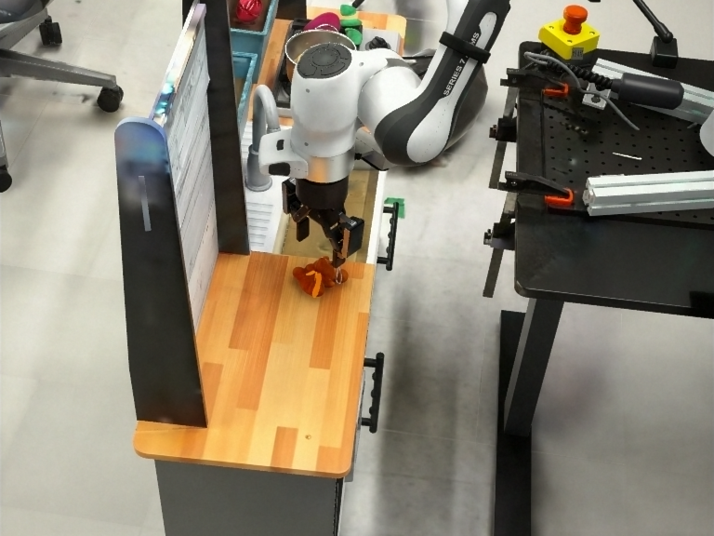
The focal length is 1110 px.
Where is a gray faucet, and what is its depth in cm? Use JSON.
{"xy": [258, 123], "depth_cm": 177.2}
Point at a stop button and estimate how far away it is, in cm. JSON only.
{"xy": [575, 40], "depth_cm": 184.0}
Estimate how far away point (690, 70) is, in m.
1.894
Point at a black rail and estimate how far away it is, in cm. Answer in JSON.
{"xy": [389, 267], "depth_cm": 231.4}
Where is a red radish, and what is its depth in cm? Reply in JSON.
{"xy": [246, 6], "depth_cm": 196.1}
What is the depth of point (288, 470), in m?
1.478
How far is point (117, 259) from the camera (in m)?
2.537
